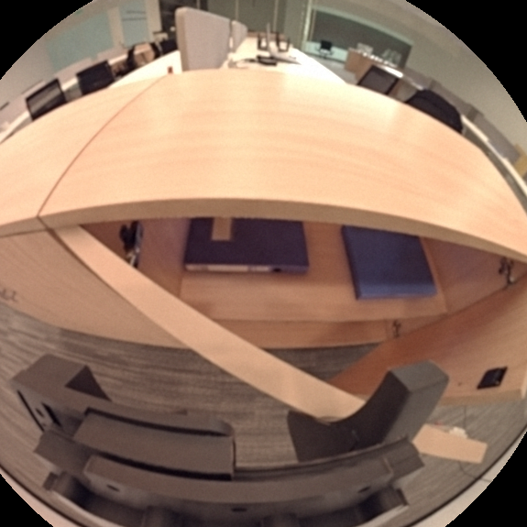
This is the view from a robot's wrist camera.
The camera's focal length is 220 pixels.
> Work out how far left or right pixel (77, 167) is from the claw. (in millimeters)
155 millimetres to the left.
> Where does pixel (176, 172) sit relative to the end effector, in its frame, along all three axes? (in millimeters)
41 millimetres to the left; 166 millimetres up; 44 millimetres forward.
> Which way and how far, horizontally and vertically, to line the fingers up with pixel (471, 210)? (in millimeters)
263 millimetres to the right; 166 millimetres up.
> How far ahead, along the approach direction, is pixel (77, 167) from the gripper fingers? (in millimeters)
Roughly 67 millimetres.
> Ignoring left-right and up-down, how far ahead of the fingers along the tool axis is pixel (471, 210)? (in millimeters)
Roughly 46 millimetres.
